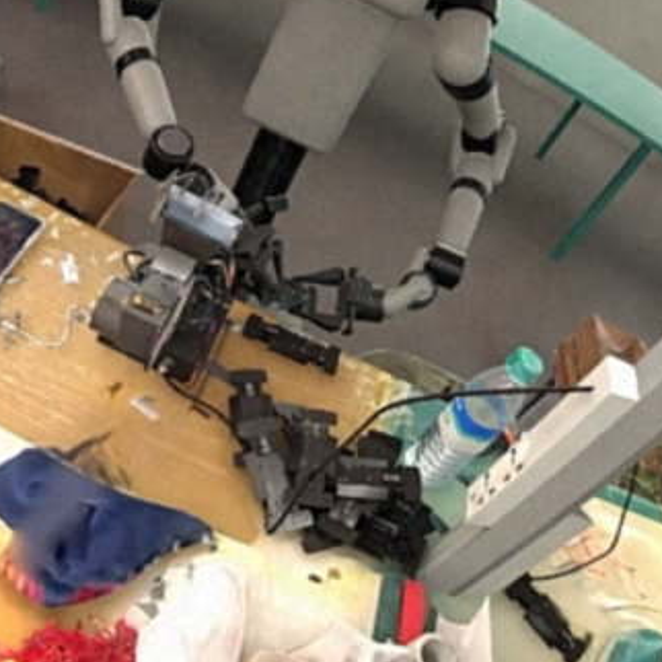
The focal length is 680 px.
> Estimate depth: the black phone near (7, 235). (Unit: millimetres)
763 millimeters
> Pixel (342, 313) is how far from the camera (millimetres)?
1037 millimeters
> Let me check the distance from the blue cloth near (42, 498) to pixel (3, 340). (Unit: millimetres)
204 millimeters
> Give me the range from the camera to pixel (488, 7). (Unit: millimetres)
899 millimeters
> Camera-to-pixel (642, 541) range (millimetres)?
887 millimeters
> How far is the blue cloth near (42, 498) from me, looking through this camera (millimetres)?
567 millimeters
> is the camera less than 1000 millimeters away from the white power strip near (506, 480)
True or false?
true
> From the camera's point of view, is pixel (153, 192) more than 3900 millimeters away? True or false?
false
